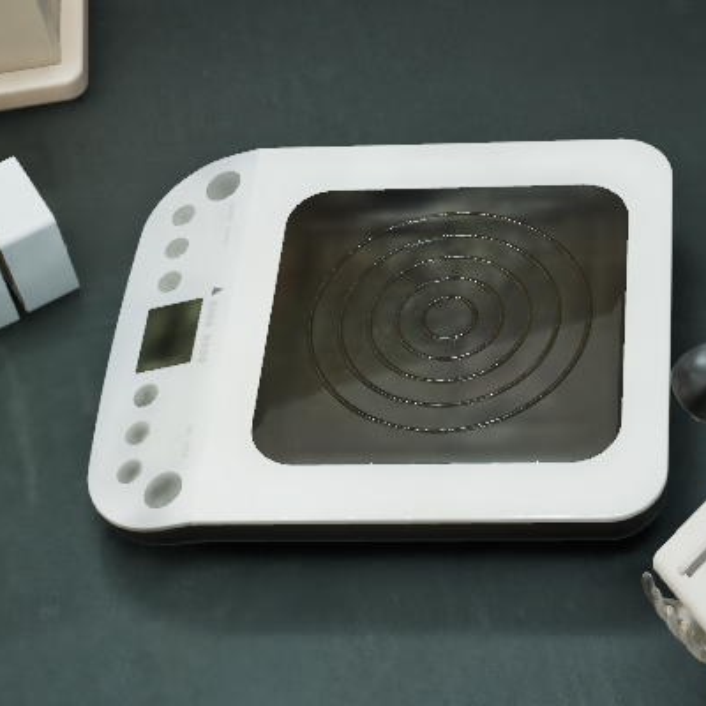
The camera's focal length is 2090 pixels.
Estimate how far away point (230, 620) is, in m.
0.636
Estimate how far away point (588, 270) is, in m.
0.664
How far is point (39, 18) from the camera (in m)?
0.767
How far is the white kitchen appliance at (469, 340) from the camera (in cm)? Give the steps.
Actual span ≈ 18.1 cm
Edge pixels: (113, 345), (670, 338)
Span in pixels = √((670 - 113)² + (345 - 338)²) = 557 px
Depth = focal length · actual span / span in pixels = 2090 · 18.1 / 557 = 67.9 cm
